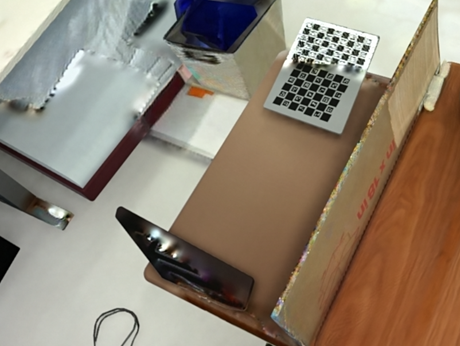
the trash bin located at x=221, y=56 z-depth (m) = 2.0
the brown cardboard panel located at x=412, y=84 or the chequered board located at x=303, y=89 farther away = chequered board
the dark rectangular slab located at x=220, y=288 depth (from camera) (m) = 1.1
